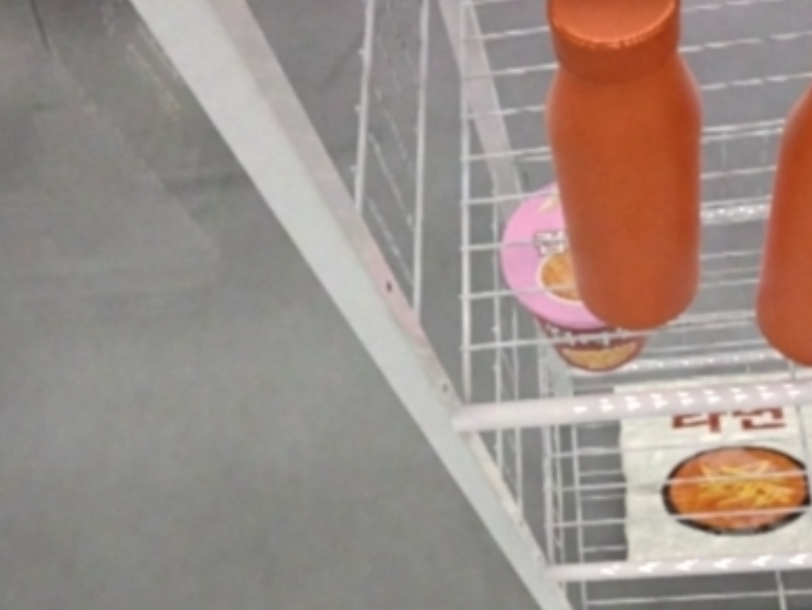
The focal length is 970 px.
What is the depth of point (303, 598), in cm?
96.4
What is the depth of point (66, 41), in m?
1.374
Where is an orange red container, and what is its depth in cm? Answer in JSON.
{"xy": [651, 144], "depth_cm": 28.0}
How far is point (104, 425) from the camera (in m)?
1.087
